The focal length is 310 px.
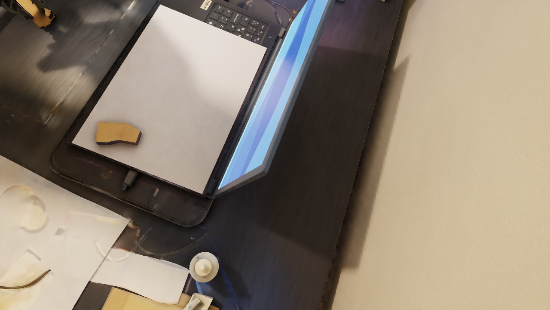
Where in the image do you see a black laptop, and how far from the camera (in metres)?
[268,84], 0.492 metres

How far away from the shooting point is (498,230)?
0.267 metres

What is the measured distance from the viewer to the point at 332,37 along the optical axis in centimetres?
66.9

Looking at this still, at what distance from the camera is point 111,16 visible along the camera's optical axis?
594mm

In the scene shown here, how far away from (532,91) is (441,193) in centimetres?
13.5

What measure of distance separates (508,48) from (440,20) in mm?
260

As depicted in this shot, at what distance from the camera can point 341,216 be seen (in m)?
0.547

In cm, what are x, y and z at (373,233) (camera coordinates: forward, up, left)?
(49.5, -12.4, -15.6)

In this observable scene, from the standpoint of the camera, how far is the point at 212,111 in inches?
20.77

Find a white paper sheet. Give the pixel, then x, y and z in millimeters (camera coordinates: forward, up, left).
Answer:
(182, 100), at (525, 92, 156)

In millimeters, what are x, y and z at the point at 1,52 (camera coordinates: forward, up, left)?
(536, 175, 469)

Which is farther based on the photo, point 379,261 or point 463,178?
point 379,261

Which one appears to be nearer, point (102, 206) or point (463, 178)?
point (463, 178)

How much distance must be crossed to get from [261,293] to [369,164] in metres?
0.325

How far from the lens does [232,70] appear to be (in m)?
0.559

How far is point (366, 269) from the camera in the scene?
0.470m

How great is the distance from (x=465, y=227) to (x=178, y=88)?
0.454 m

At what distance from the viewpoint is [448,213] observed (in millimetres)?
339

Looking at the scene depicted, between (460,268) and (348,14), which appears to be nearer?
(460,268)
